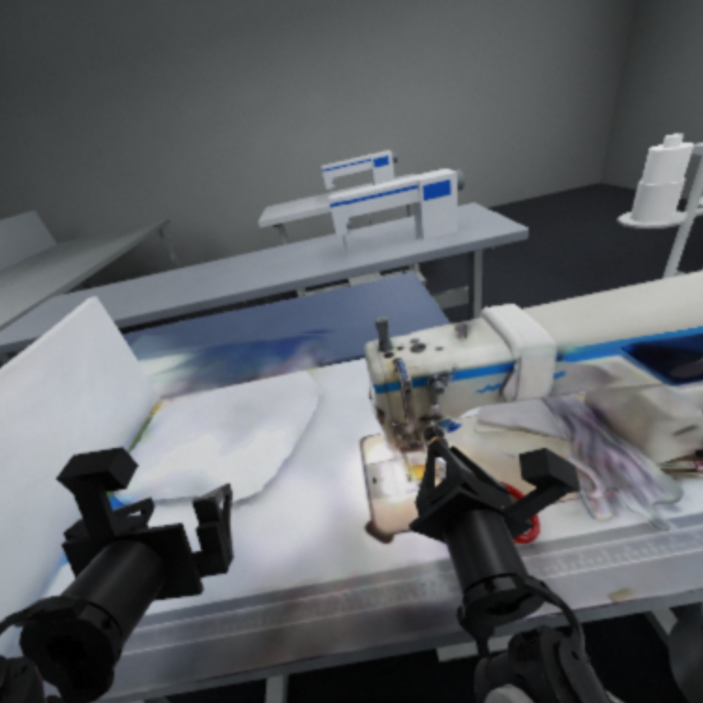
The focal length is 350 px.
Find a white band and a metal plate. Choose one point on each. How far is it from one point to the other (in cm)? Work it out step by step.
White band: pixel (531, 357), depth ≈ 37.5 cm
Metal plate: pixel (383, 492), depth ≈ 51.6 cm
Gap in the image plane ≈ 24.6 cm
Depth gap = 51.6 − 37.5 = 14.1 cm
Straight-line distance = √(gap in the image plane² + depth gap²) = √(24.6² + 14.1²) = 28.4 cm
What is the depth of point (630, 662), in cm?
84.3
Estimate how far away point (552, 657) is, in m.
0.220
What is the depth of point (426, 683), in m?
0.883
